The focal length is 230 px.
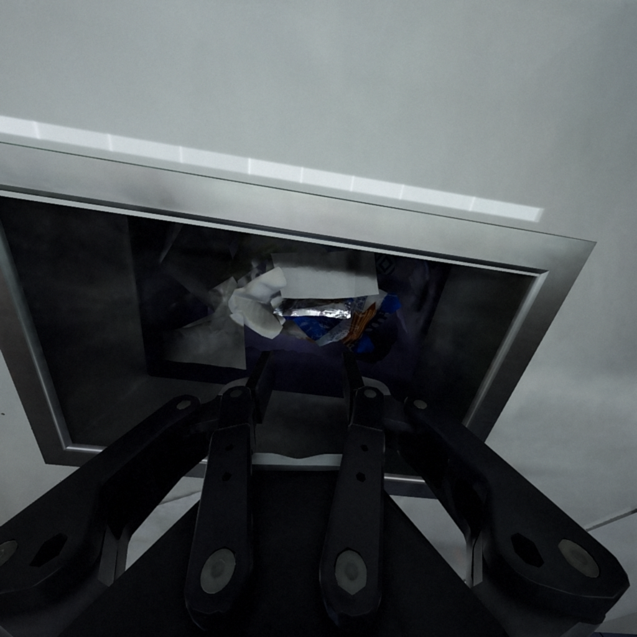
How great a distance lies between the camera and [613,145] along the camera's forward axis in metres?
0.092

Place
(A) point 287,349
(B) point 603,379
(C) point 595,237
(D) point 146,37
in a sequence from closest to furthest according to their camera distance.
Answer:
1. (D) point 146,37
2. (C) point 595,237
3. (B) point 603,379
4. (A) point 287,349

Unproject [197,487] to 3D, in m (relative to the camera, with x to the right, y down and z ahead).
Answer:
(-0.088, 0.123, 0.164)

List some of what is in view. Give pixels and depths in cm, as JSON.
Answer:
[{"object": "flat rectangular sheet", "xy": [349, 276], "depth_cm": 25.0}]

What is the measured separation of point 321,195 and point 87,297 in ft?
0.546

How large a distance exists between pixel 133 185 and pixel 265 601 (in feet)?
0.457

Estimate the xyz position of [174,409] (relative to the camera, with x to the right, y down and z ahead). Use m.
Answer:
(-0.055, 0.035, 0.087)

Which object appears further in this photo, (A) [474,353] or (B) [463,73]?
(A) [474,353]

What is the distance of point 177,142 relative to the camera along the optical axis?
0.090 meters

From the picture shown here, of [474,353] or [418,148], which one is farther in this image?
[474,353]

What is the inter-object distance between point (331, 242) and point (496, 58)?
0.285ft

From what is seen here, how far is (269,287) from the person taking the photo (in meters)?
0.268

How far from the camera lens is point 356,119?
88mm

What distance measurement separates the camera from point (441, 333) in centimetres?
18.3

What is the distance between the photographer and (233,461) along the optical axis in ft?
0.206

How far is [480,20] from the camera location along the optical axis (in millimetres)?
79

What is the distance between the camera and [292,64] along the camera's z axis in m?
0.082

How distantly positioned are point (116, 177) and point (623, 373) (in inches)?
11.01
